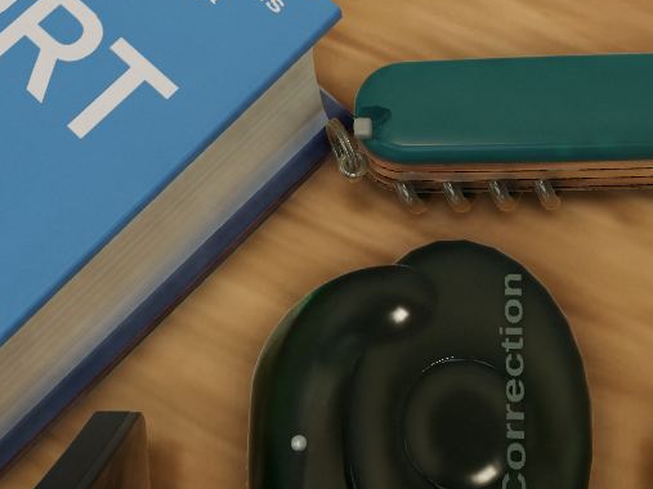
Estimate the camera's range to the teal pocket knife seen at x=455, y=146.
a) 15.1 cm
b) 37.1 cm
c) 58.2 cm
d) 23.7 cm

a

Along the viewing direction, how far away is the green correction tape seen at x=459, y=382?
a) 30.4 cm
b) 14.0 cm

b

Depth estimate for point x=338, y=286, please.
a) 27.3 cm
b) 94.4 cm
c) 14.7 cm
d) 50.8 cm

c

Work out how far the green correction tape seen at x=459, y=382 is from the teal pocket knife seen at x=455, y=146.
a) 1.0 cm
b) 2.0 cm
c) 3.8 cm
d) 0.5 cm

c

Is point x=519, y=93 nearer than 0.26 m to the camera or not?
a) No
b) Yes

b

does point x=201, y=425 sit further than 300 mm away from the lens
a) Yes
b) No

b

